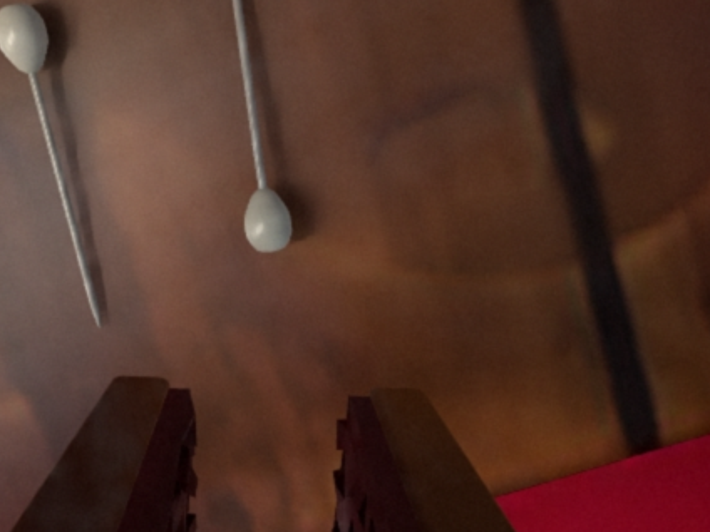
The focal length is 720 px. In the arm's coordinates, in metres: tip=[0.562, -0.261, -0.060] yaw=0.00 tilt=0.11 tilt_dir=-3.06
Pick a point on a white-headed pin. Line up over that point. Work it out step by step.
White-headed pin: pixel (22, 24)
Where the gripper would land: (287, 371)
Offset right in the picture ~ -0.033 m
Offset up in the picture ~ 0.043 m
Picture right, in the arm's axes = (cos(yaw), sin(yaw)) = (cos(0.00), sin(0.00)) = (1.000, 0.000)
Picture up, in the arm's axes = (-sin(yaw), cos(yaw)) = (0.000, 1.000)
Move = offset right * picture right + offset up * picture up = -0.033 * (1.000, 0.000) + 0.043 * (0.000, 1.000) = (-0.033, 0.043) m
Goal = tip + move = (0.562, -0.261) + (-0.033, 0.043) = (0.529, -0.218) m
Length of the move = sqrt((-0.033)**2 + 0.043**2) = 0.054 m
Lined up already (within 0.02 m)? 0.054 >= 0.02, so no
